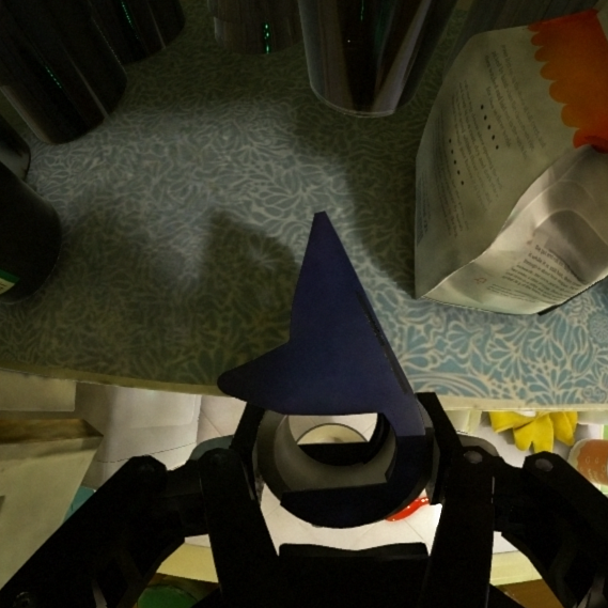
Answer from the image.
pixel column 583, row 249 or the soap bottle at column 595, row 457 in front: pixel column 583, row 249
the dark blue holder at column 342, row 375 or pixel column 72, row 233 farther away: pixel column 72, row 233
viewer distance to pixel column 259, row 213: 21 cm
